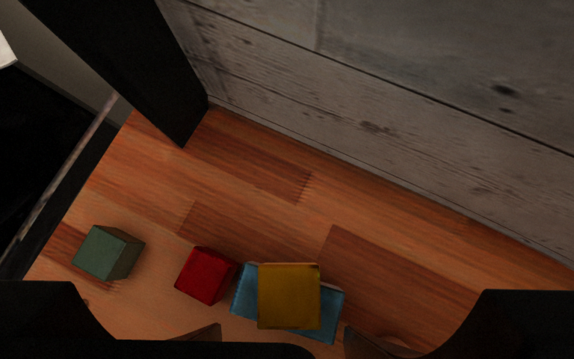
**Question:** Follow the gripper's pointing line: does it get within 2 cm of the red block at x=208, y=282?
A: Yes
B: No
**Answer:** B: No

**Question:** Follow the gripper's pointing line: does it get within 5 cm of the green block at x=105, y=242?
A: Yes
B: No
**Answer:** B: No

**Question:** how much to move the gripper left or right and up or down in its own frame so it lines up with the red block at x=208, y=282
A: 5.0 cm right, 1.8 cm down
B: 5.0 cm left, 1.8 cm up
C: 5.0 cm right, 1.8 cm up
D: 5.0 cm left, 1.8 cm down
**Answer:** D: 5.0 cm left, 1.8 cm down

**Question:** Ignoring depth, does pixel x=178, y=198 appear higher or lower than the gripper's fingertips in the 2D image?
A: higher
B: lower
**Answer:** A: higher

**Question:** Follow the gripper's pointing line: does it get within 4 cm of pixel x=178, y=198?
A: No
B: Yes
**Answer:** A: No

